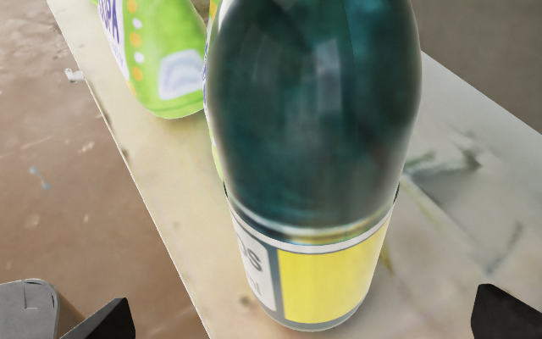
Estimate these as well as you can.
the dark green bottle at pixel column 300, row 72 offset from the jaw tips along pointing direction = 31 millimeters
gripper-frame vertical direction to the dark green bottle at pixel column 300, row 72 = up
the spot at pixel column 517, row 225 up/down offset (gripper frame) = 84 millimeters down
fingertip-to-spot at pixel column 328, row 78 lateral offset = 7 millimeters to the right
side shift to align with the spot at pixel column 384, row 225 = 40 millimeters to the right
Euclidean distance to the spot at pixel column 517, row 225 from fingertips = 238 millimeters
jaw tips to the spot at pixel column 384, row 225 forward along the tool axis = 71 millimeters
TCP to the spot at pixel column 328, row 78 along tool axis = 31 millimeters
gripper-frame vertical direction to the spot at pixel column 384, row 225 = down
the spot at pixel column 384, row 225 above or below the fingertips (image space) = above
